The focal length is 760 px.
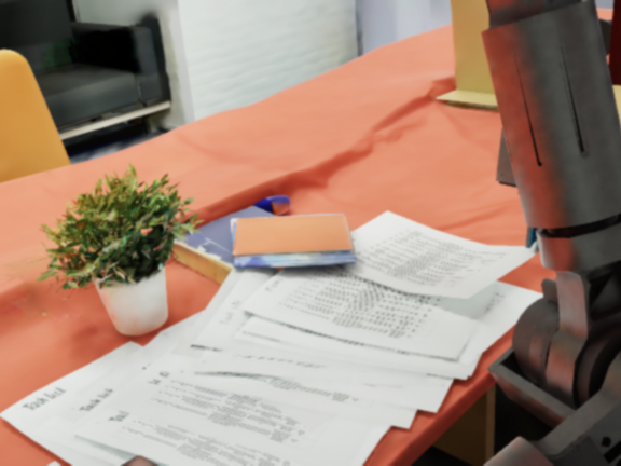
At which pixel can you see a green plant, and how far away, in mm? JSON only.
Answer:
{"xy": [137, 279], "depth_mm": 1065}

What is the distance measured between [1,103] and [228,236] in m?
0.836

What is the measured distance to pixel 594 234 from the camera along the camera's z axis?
407 millimetres

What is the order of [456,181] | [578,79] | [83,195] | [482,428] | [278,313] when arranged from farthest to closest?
[482,428], [456,181], [278,313], [83,195], [578,79]

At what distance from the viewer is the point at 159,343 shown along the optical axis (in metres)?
1.080

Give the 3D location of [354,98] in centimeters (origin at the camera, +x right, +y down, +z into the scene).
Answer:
(12.4, -38.3, 215.8)

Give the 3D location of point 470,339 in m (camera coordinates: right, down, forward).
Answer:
(0.214, 0.142, 1.017)

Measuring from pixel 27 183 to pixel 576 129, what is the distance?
1548 mm

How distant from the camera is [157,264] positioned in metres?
1.075

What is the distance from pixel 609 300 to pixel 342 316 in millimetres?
675

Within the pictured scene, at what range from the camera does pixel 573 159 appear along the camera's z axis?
395 mm

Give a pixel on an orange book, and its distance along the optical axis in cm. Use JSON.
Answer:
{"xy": [302, 240], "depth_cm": 125.1}

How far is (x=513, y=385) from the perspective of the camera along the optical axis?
1.550 ft

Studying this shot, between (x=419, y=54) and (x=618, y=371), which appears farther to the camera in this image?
(x=419, y=54)

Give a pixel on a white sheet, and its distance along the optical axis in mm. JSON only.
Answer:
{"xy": [403, 266], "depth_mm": 1217}

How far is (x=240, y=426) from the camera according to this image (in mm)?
895

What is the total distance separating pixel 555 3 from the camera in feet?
1.289

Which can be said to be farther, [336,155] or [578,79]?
[336,155]

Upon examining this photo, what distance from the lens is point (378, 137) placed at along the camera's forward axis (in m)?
1.763

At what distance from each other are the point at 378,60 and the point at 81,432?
1.927 meters
